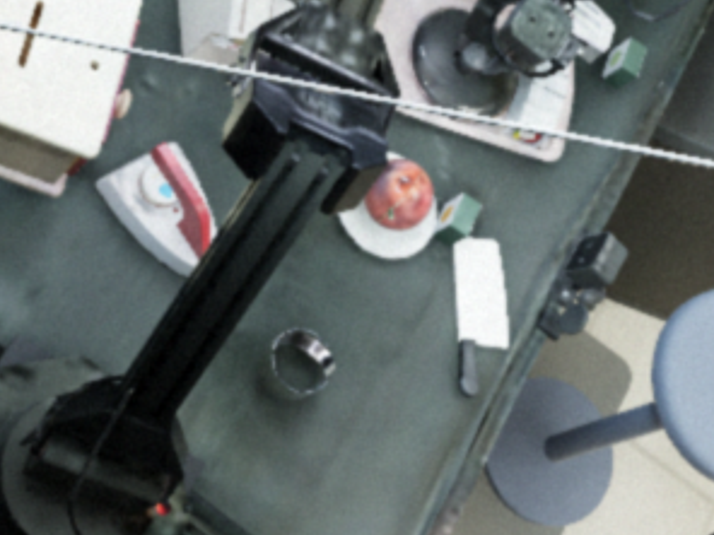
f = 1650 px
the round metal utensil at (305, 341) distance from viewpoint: 1.36m.
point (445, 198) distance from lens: 1.53m.
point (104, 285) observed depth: 1.36m.
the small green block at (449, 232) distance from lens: 1.49m.
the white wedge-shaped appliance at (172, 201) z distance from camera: 1.37m.
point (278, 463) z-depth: 1.38m.
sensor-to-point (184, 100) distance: 1.44m.
